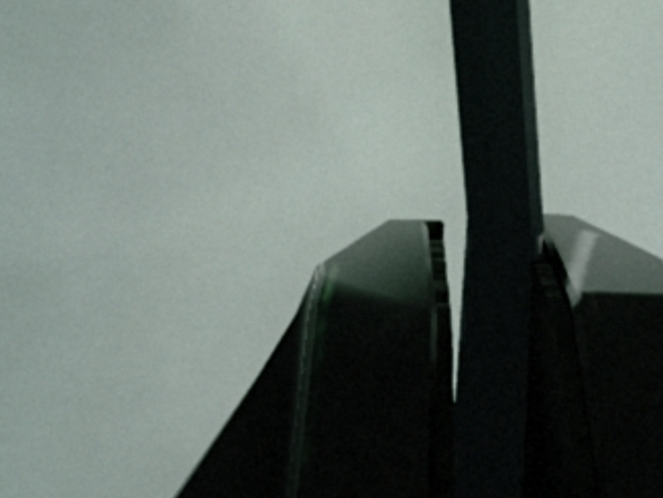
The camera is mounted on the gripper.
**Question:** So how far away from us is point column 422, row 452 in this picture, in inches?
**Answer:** 2.7 inches

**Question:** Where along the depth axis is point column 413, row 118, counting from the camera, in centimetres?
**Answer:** 13.6 centimetres

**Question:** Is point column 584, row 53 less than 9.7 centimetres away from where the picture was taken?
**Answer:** no

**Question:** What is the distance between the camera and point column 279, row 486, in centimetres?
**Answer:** 7.5 centimetres

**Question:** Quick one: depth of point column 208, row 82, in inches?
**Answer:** 4.7 inches

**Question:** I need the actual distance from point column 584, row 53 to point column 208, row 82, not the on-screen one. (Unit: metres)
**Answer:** 0.048 metres

